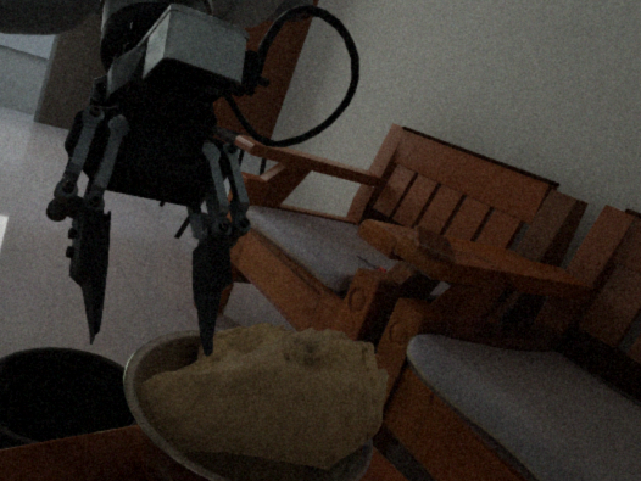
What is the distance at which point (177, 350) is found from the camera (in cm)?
52.7

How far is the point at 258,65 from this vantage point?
29.3 cm

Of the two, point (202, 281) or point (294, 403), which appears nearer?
point (202, 281)

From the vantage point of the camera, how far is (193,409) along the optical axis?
417 millimetres

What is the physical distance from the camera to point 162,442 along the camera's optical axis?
38.8 cm

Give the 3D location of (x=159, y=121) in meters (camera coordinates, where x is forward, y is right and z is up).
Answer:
(0.302, -0.094, 0.067)

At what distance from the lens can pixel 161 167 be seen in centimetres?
28.9

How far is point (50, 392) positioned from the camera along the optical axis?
87.1cm

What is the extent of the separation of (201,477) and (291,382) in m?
0.09

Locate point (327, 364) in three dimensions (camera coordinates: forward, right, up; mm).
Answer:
(467, 1, -103)

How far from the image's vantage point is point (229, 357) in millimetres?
502

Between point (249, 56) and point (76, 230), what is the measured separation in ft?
0.41

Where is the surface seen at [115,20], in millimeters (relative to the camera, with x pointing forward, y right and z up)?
(316, -126, 132)

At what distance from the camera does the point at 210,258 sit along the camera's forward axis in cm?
28.1

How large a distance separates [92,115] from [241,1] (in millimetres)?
256

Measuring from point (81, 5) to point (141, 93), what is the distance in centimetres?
48.2

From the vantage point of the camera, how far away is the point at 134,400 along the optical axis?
1.372ft

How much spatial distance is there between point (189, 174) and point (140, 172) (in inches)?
1.06

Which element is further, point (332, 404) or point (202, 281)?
point (332, 404)

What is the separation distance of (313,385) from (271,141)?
0.19m
